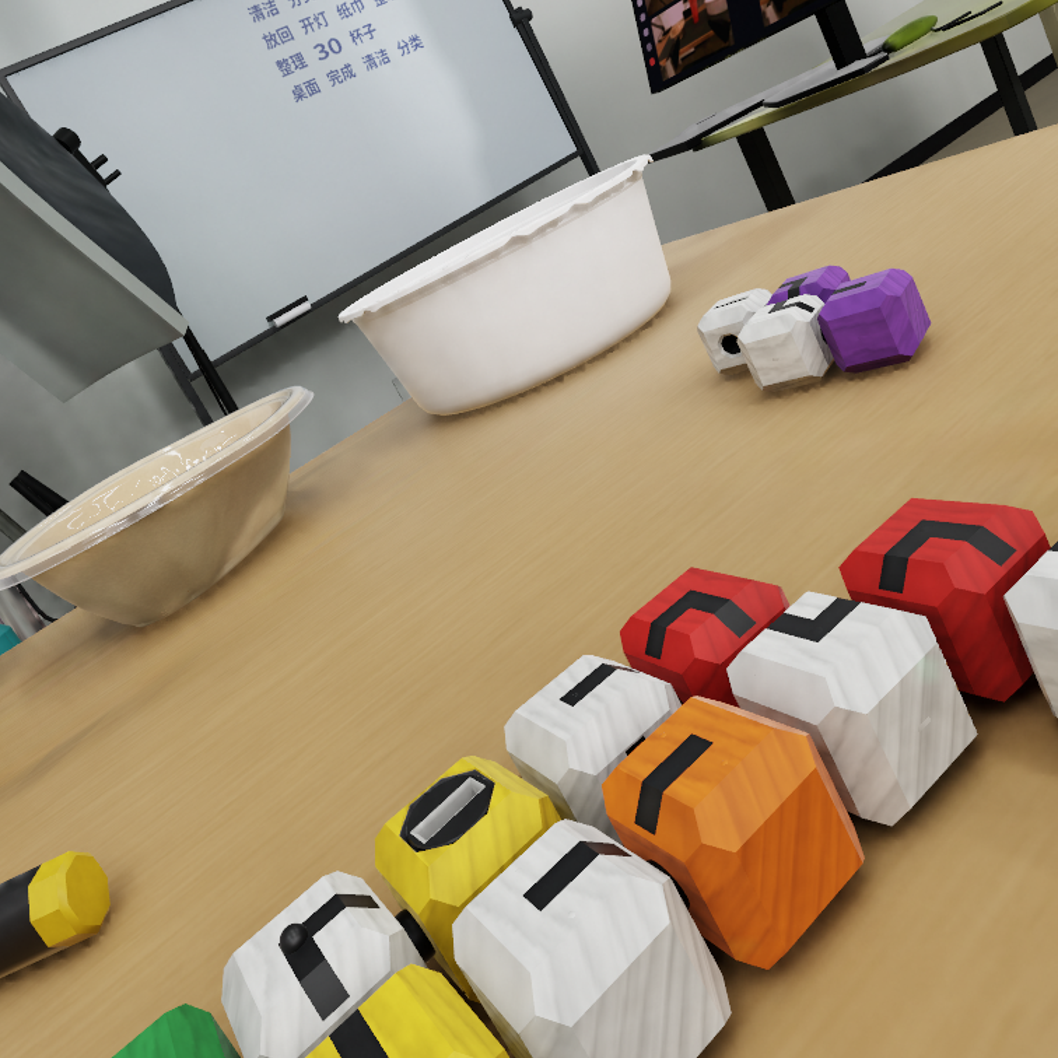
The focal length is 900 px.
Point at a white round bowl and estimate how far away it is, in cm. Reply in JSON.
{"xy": [608, 276], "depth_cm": 53.2}
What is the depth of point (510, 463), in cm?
43.4
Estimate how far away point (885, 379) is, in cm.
30.9
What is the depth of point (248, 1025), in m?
0.137
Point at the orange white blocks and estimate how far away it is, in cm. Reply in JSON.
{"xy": [701, 831], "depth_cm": 12.7}
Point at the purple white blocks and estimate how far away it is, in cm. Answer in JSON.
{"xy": [845, 329], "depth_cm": 31.5}
